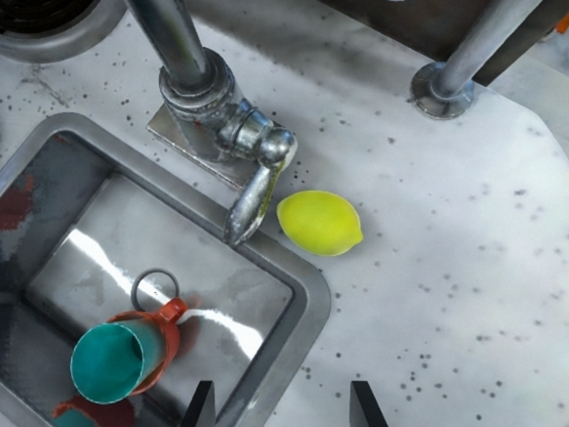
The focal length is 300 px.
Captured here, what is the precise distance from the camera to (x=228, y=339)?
0.257 m

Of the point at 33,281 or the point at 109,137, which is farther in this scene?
the point at 33,281

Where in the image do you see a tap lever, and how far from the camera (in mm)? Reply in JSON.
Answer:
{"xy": [241, 220], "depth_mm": 172}

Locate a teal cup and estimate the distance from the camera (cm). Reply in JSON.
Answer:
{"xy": [116, 355], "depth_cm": 23.2}

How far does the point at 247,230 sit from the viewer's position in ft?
0.575

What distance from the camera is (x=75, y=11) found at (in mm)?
224

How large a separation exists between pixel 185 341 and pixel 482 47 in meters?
0.292

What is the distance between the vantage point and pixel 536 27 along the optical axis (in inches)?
6.77

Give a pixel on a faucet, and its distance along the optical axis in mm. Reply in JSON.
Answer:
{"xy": [176, 23], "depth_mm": 107}

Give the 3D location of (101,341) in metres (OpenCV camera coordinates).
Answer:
(-0.133, 0.093, 0.215)

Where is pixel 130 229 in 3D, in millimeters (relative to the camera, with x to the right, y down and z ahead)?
(-144, 15, 277)

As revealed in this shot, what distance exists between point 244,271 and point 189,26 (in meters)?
0.196

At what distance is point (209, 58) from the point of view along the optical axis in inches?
5.69

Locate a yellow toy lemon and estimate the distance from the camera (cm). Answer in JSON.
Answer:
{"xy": [310, 220], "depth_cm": 17.3}

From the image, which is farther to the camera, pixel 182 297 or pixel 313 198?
pixel 182 297

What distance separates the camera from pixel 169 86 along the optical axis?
0.143 m

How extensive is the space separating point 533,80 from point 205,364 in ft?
3.465

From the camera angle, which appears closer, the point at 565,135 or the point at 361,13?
the point at 361,13

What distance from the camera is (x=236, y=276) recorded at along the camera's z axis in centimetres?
26.7

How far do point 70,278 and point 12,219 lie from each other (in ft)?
0.232

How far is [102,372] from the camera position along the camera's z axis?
0.212 meters
